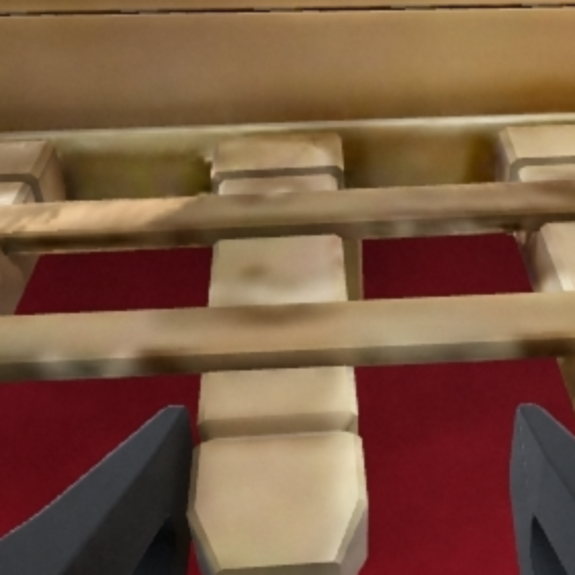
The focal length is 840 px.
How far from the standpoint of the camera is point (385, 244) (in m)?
0.232

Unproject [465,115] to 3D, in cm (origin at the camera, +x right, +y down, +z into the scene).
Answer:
(3.9, -3.7, 18.0)

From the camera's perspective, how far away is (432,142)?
0.559 feet

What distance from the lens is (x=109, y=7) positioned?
0.573 feet

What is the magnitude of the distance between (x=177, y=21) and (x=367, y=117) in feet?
0.146

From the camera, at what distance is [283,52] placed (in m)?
0.177

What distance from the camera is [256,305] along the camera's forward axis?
12.7cm

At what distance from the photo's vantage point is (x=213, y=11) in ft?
0.589

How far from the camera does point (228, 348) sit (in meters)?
0.120

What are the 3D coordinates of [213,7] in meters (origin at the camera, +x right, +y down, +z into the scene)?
(-0.015, -0.058, 0.174)

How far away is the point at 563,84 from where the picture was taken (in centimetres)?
17.7

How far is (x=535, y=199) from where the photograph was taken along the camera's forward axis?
0.144 meters

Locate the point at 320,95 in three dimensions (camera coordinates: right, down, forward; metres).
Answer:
(0.007, -0.041, 0.179)

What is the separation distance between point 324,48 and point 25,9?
0.062m
